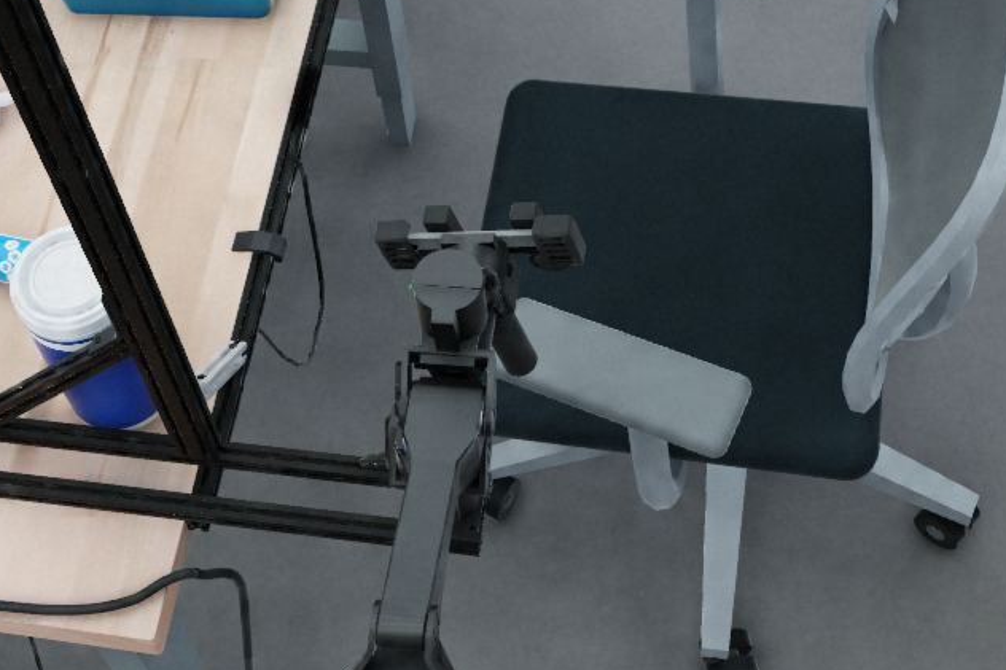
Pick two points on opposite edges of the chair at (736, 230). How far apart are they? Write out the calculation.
Actual span: about 57.7 cm
Endpoints: (487, 196), (977, 263)
Apparent span = sqrt((977 - 487)^2 + (263 - 196)^2) = 495 px
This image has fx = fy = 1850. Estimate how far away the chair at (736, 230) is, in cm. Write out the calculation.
Depth = focal length * actual span / apparent span = 1850 * 57.7 / 495 = 215.6 cm
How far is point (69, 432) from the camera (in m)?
1.775
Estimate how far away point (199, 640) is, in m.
2.541
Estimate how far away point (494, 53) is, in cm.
305.2
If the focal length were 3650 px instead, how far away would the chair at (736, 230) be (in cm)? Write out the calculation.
Depth = focal length * actual span / apparent span = 3650 * 57.7 / 495 = 425.5 cm
